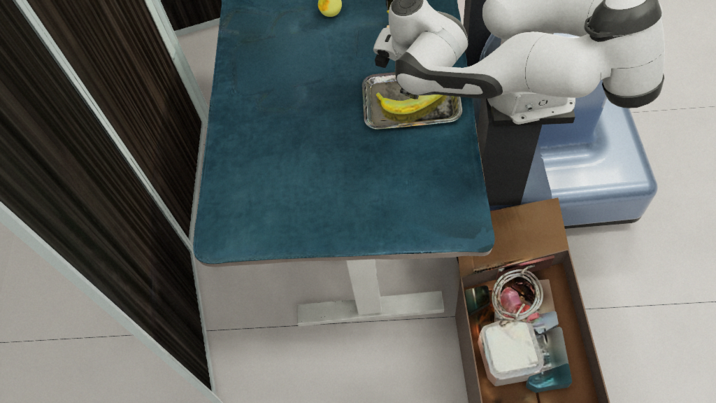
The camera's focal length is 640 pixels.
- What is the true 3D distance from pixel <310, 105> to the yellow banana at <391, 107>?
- 0.23 metres.
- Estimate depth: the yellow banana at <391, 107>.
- 1.67 metres.
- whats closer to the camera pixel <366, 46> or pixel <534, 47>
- Pixel <534, 47>.
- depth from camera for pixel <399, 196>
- 1.57 metres.
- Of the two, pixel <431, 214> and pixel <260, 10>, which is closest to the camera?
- Pixel <431, 214>.
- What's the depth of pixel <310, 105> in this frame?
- 1.74 metres.
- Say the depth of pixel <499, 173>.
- 1.87 metres.
